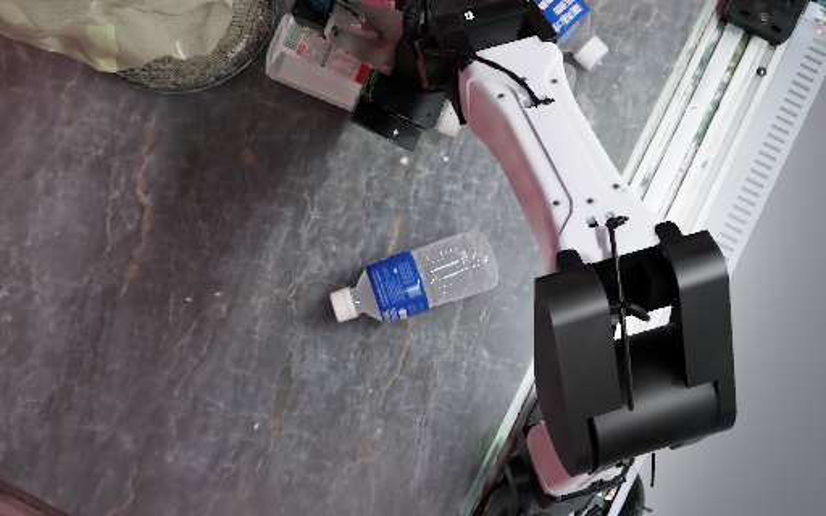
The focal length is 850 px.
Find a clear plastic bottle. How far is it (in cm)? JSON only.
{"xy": [446, 273], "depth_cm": 80.1}
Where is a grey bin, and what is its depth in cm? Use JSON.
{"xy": [221, 74], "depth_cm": 87.8}
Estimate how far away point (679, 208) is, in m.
0.880
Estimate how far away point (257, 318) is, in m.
0.846
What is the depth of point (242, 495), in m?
0.820
